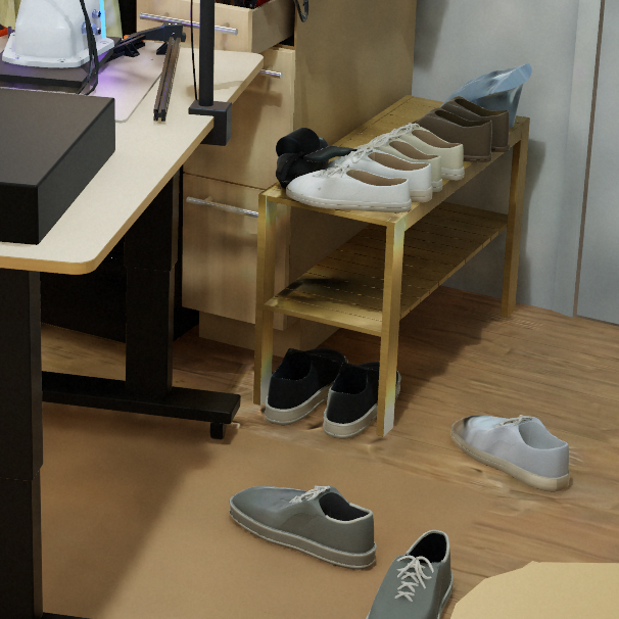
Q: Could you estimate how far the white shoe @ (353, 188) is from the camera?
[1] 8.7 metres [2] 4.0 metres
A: 2
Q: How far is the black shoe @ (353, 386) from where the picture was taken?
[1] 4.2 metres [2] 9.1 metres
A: 1
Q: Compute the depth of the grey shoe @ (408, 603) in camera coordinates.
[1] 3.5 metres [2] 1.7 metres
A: 1
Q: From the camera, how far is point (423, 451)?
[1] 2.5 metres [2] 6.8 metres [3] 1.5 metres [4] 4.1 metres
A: 4
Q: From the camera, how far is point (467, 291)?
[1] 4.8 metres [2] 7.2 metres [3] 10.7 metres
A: 1
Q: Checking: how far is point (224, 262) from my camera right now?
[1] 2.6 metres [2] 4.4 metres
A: 2
